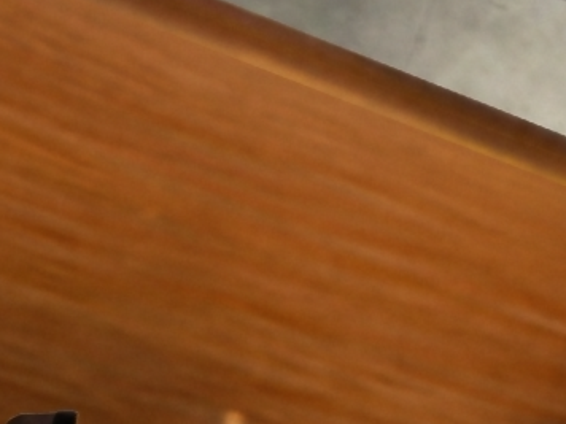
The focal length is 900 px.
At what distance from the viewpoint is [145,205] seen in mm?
175

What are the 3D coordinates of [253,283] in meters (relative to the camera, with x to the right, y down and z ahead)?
(-0.006, 0.014, 0.183)

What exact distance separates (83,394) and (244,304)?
3.7 cm

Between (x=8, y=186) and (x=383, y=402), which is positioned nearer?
(x=8, y=186)

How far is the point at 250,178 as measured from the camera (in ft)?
0.58

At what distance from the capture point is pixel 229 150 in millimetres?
175

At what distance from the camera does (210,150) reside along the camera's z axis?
17.4 centimetres

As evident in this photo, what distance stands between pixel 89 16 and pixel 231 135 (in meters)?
0.04

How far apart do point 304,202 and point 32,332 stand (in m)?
0.06

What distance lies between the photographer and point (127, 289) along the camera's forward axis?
0.18 m

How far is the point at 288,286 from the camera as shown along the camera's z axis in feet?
0.60

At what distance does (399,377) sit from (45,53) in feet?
0.32

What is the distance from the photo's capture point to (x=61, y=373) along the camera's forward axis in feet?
0.60

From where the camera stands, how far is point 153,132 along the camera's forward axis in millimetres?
172

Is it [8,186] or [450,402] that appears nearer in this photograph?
[8,186]

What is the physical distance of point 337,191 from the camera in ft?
0.59

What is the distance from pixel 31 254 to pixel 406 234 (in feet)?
0.24

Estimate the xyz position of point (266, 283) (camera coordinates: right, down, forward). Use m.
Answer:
(-0.003, 0.014, 0.183)

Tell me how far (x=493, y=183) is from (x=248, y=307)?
0.182 ft

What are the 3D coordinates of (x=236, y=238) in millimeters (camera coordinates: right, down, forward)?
(-9, 5, 180)
